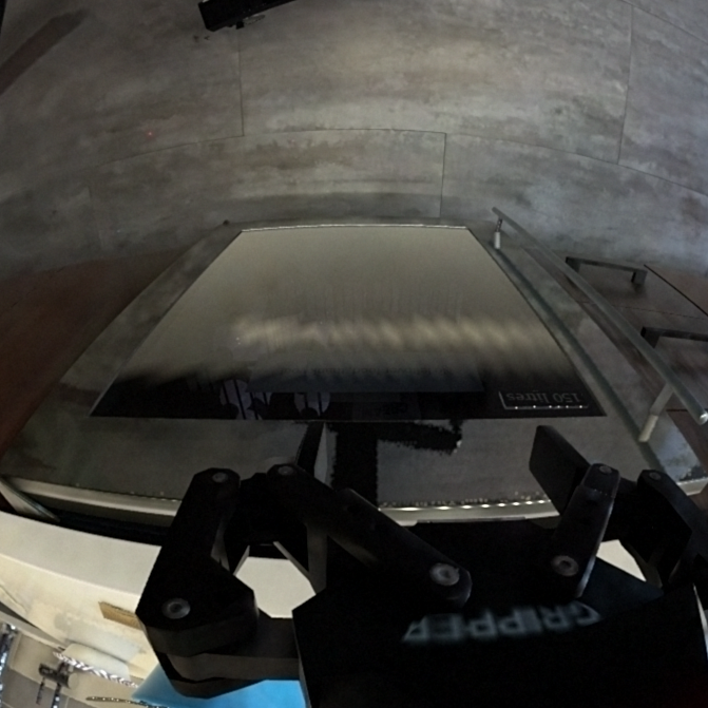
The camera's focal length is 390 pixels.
Give the depth of the point at x=53, y=352 relative to the camera. Measure in centimetres.
=> approx. 47.6 cm
Work out which of the point at x=432, y=592 and the point at x=472, y=148 is closer to the camera.
=> the point at x=432, y=592
How far does the camera sit from the point at x=83, y=377, in centimetres?
=> approx. 34.2 cm
How far is the point at x=549, y=576 from the point at x=442, y=164, in centimetres?
=> approx. 93.0 cm
I'd like the distance from the camera to the point at x=442, y=164. Measure in centimetres.
=> approx. 83.4 cm
Depth estimate for the point at x=549, y=576, please. Measure in centimetres.
=> approx. 6.0 cm
